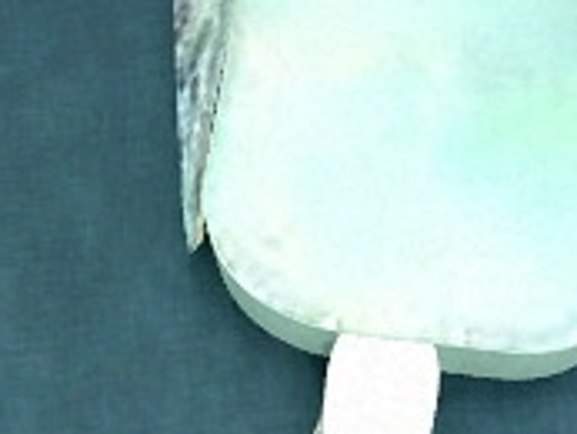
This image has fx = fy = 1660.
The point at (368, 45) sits 0.500 m from the camera.
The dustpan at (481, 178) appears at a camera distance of 0.474 m.
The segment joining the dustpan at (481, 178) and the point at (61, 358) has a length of 0.135 m.
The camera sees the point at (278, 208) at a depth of 0.469 m.
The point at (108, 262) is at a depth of 0.502 m.
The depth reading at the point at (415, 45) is 0.500 m.
